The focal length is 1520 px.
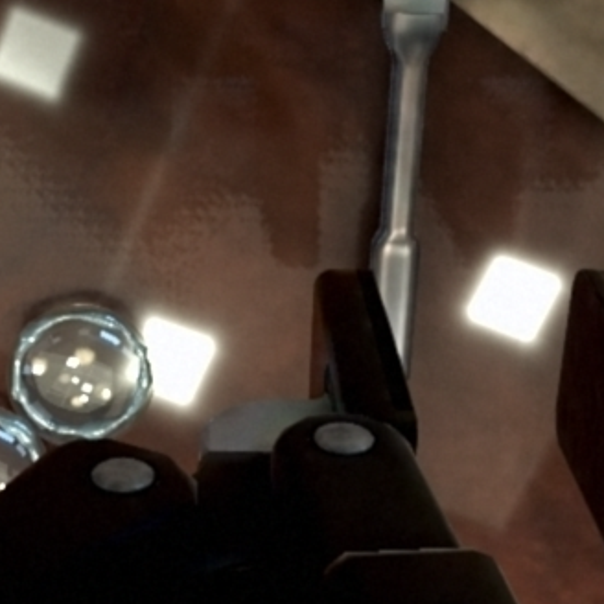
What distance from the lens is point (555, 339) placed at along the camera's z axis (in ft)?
0.665

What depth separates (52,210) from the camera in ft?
0.620

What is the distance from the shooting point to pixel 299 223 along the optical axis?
19.3 cm

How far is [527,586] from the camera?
21.8 cm

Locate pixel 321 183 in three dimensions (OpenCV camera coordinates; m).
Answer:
(0.002, -0.015, 0.191)

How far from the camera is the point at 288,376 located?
0.661 ft

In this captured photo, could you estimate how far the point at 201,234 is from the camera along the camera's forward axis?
0.630 feet

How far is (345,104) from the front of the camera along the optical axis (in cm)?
18.7

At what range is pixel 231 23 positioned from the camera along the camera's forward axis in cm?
18.2

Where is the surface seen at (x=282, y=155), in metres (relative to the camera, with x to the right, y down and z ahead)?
(-0.002, -0.018, 0.189)

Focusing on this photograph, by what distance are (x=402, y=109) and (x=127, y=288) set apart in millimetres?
42
